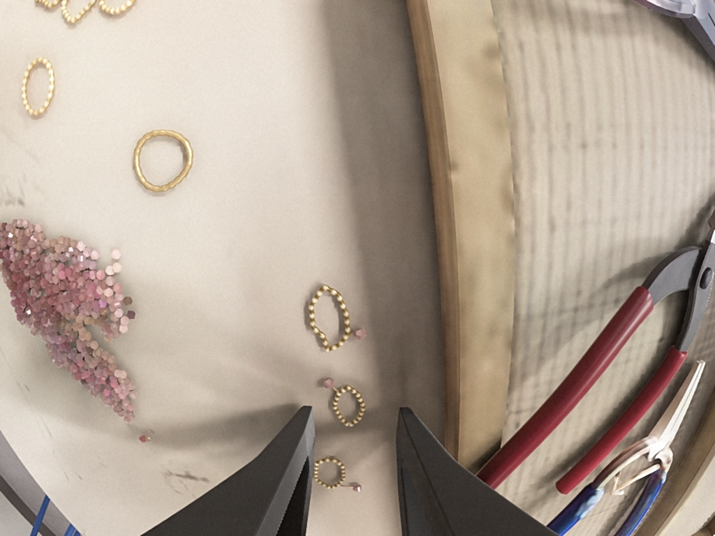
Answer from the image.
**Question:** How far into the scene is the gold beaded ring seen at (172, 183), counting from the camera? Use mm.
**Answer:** around 82 millimeters

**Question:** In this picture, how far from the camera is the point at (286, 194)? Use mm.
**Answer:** around 85 millimeters

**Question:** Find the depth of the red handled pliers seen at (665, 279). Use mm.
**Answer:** around 73 millimeters

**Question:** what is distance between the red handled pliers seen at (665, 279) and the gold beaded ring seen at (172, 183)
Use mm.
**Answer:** around 128 millimeters

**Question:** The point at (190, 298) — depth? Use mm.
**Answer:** around 95 millimeters

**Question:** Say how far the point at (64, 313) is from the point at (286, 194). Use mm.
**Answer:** around 86 millimeters

